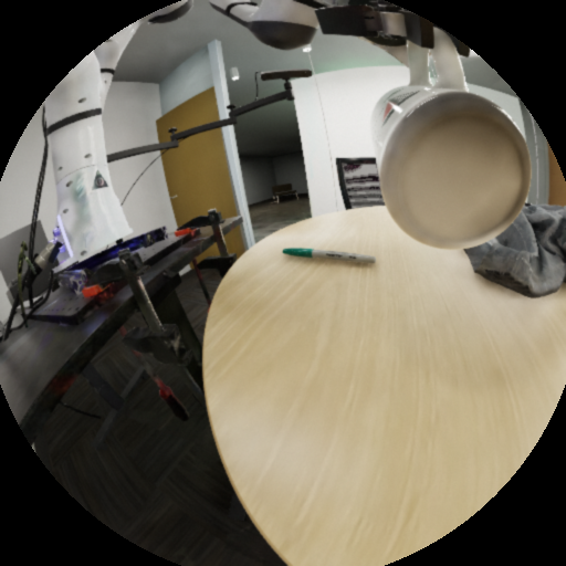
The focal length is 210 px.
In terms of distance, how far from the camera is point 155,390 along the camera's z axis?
93.1 centimetres

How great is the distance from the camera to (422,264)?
0.21 m

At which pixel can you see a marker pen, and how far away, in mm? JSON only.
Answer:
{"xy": [315, 252], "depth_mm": 270}

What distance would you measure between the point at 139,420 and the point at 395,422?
124.3 centimetres

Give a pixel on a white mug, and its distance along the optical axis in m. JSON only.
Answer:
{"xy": [428, 161], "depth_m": 0.068}

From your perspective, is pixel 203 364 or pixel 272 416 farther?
pixel 203 364

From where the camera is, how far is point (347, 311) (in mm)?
164

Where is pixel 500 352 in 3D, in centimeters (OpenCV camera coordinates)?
(15.0, 4.8, 8.0)

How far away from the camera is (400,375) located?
9.8 cm

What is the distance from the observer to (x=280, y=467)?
0.219ft

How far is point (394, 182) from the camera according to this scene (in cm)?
8.2

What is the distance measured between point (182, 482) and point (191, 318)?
1.25 m

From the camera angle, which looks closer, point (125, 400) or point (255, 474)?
point (255, 474)

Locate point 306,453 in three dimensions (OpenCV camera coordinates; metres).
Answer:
(0.011, 0.078, 0.071)

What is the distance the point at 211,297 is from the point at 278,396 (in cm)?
185.8

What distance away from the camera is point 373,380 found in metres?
0.10

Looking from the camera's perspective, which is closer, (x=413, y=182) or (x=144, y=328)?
(x=413, y=182)

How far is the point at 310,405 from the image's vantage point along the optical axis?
9.6 centimetres

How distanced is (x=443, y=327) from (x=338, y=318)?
0.09 metres
